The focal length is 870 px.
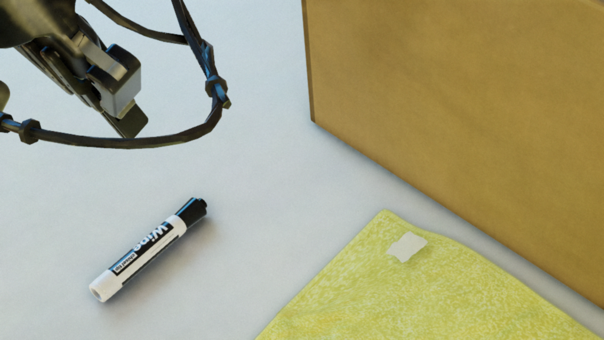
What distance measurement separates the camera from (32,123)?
0.395 meters

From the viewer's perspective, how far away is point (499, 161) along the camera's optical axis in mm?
656

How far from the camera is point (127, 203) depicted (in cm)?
76.8

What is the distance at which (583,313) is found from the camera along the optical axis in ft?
2.204

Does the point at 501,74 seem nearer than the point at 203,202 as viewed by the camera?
Yes

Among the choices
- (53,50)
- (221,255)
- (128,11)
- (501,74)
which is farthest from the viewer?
(128,11)

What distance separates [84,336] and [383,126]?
0.297 metres

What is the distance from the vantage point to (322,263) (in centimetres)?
71.4

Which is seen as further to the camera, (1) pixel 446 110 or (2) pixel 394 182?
(2) pixel 394 182

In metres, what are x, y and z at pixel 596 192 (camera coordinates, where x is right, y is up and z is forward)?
(0.202, -0.016, 0.599)

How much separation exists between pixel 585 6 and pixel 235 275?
1.141 ft

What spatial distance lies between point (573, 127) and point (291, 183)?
0.904 ft

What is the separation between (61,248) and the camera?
73.7 centimetres

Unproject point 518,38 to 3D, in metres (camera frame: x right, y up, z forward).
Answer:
(0.140, 0.085, 0.566)

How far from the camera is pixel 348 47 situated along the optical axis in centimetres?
70.9

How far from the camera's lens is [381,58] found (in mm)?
686

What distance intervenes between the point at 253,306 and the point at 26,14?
0.979ft

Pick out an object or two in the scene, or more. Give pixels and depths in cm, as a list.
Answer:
- dry-erase marker (144,248): 70.9 cm
